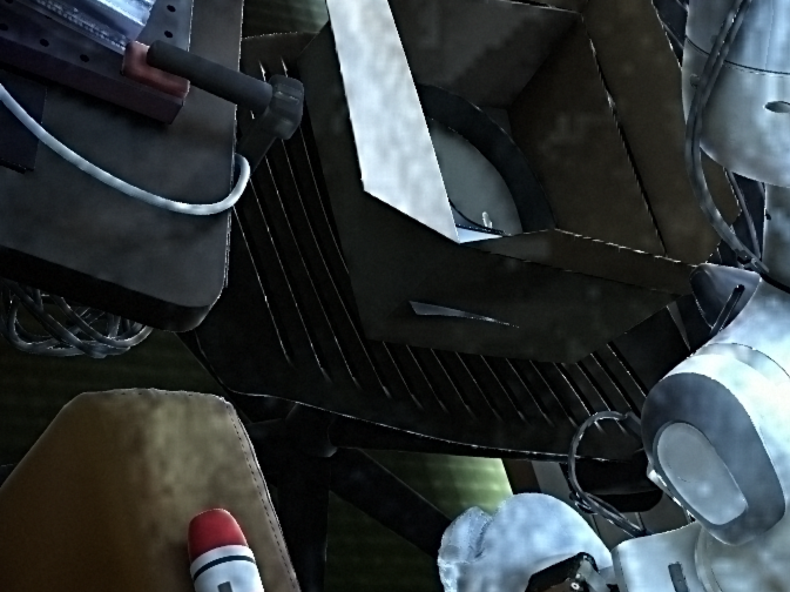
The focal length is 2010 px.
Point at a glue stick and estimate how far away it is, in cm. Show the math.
Pixel: (220, 585)
Opposite edges: (192, 579), (254, 562)
Apparent size = √((254 - 192)² + (579 - 562)²) = 64 px
Physical size ≈ 3.4 cm
Distance from the camera = focal length · physical size / apparent size = 2010 · 3.4 / 64 = 106.8 cm
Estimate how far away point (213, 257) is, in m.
1.176
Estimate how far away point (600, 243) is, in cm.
148.2
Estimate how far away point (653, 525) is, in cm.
189.1
